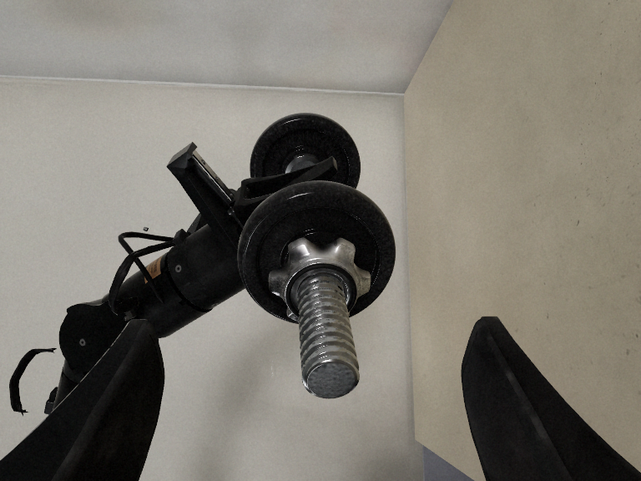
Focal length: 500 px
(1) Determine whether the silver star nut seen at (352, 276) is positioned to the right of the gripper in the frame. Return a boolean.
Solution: true
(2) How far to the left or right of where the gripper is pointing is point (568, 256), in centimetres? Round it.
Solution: 23 cm to the right
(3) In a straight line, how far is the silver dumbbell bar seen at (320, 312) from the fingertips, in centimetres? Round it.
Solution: 10 cm
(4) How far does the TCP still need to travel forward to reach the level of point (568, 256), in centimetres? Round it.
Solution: 28 cm
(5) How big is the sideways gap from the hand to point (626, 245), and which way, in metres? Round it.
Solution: 0.24 m to the right
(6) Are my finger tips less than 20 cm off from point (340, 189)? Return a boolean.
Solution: true
